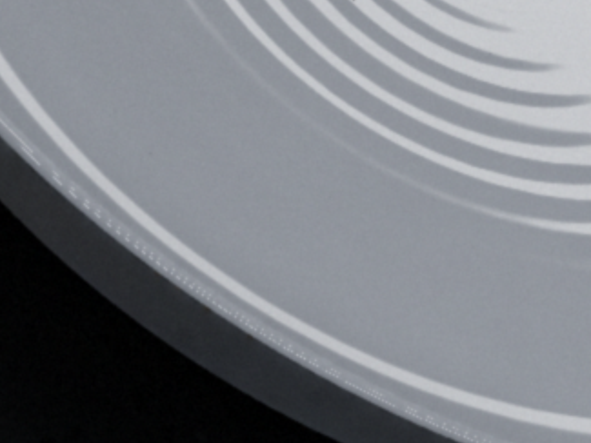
[request] Checking: how far is the point at [428, 126] from my camera right now, in centimetres? No need to be exact. Just the number.
[reply] 40
[request] The point at [111, 20] — depth, in centimetres? No need to be exact. Just the number.
[reply] 40
[request] Compute the depth of the point at [11, 431] in camera coordinates. I need it in centimetres. No need to be exact. Just the number.
[reply] 37
[request] Report the depth value at the point at [166, 182]. I need it in centimetres. No need to be exact. Just the number.
[reply] 39
[request] How far into the scene is the point at [68, 327], counting from the camera, in centimetres? No need to be exact. Just the number.
[reply] 38
[request] How far apart, point to point, are the point at [111, 20] and the point at [11, 431], in centimetres? No need to be exact. Just the number.
[reply] 5
